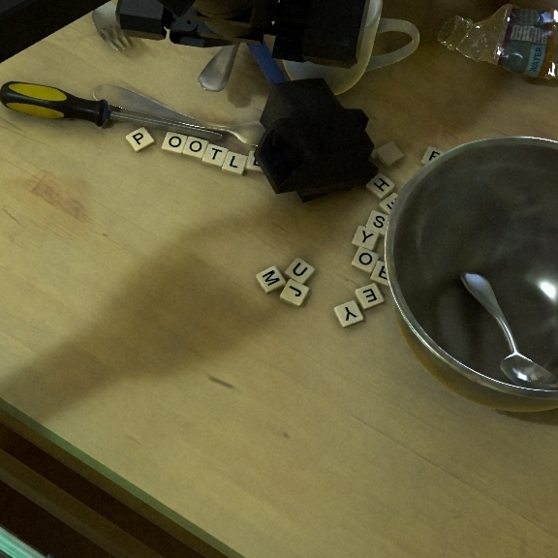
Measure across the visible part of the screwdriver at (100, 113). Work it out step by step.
Physical size ≈ 19.3 cm
Opposite edges: (0, 91), (215, 139)
Size in the image = √((215 - 0)² + (139 - 91)²) = 220 px
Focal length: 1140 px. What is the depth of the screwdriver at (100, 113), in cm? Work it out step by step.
Distance = focal length × physical size / size in the image = 1140 × 19.3 / 220 = 100.0 cm
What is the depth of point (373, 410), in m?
0.89
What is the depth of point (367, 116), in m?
1.02
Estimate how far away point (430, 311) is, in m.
0.93
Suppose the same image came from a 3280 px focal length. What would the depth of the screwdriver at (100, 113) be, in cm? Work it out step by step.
Distance = focal length × physical size / size in the image = 3280 × 19.3 / 220 = 287.7 cm
